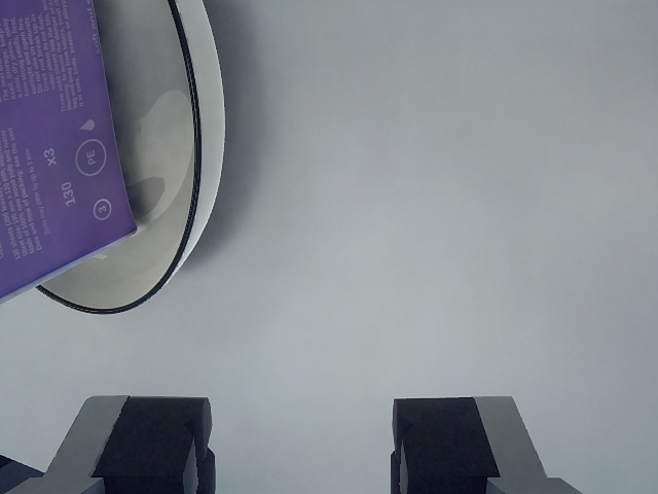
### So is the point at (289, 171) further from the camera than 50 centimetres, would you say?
No.

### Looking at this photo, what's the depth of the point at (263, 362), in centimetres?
28.4 centimetres.

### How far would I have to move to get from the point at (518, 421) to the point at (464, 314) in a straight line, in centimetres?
13.7 centimetres.

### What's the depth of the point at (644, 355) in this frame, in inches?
7.4 inches.

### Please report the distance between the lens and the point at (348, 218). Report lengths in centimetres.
23.4 centimetres.

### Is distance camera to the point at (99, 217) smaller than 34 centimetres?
Yes.

